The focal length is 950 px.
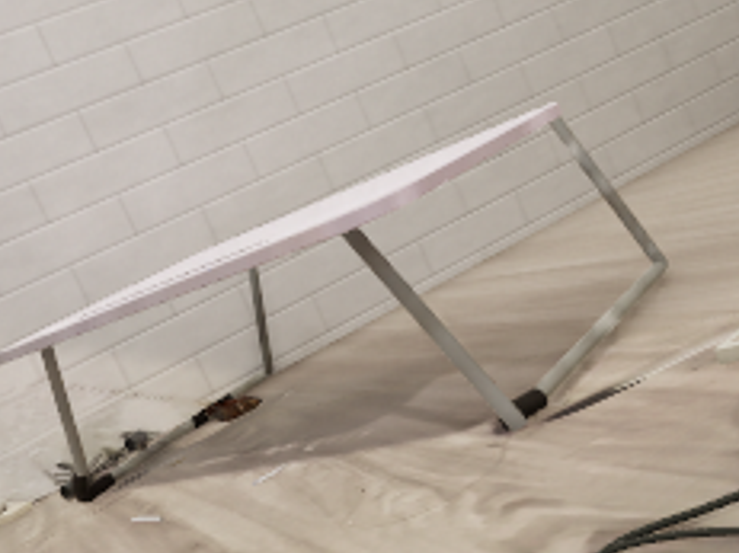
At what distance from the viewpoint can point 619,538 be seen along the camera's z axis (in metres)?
0.56

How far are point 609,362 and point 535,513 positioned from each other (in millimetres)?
284

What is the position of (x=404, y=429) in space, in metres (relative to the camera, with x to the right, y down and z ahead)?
(0.035, 0.159, 0.964)

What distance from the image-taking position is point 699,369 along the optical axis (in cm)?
79.4

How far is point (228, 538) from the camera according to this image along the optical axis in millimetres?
862

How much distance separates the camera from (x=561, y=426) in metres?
0.79

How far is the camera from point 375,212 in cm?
75.6

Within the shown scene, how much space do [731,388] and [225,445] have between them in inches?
26.95

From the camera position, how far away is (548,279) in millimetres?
1370

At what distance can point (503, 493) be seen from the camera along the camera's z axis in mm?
708

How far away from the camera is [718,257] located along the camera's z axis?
1107 millimetres

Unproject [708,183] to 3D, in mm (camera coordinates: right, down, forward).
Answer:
(532, -141, 1559)

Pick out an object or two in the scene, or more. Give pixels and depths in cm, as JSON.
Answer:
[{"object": "white folding table", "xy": [148, 295], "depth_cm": 91.3}]
